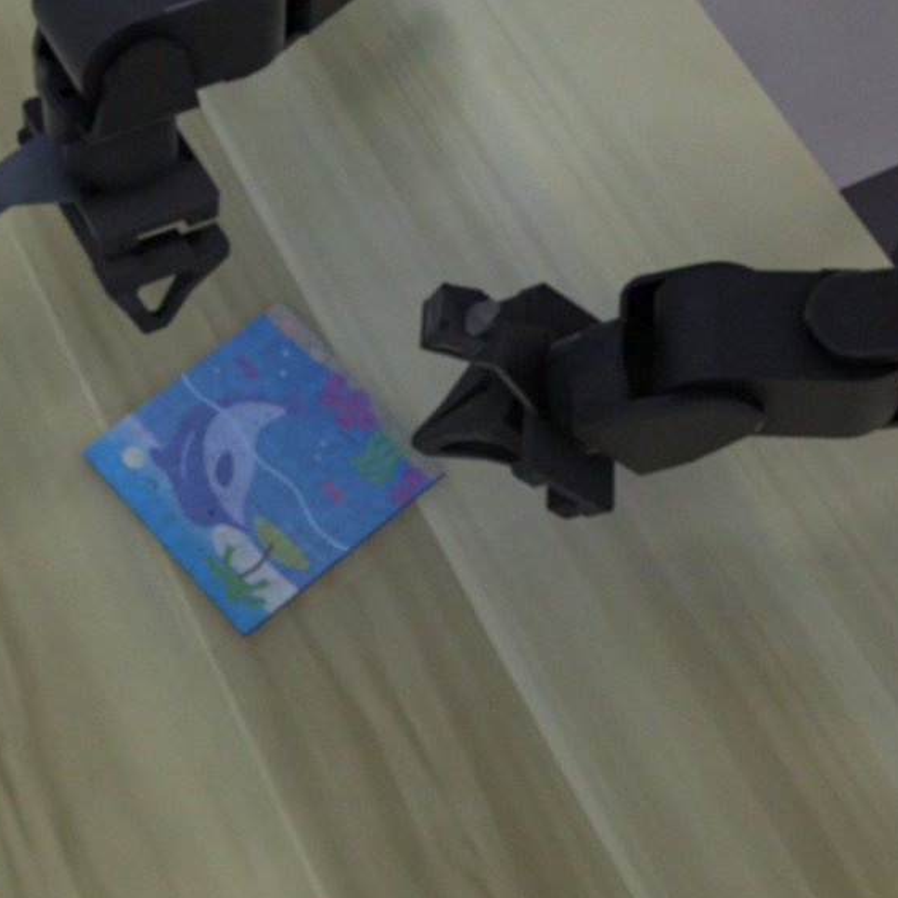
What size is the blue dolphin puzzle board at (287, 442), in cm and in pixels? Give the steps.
Actual span ~ 14.6 cm
Endpoints: (162, 545), (361, 383)
Span in pixels = sqrt((361 - 162)**2 + (545 - 383)**2) = 257 px
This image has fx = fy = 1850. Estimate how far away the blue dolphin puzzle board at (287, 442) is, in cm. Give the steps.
Depth = focal length * actual span / span in pixels = 1850 * 14.6 / 257 = 105.1 cm
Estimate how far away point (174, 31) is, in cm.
82.9
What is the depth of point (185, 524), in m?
1.02
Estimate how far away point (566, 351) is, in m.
0.88
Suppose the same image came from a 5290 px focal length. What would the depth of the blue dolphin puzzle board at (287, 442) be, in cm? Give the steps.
Depth = focal length * actual span / span in pixels = 5290 * 14.6 / 257 = 300.5 cm
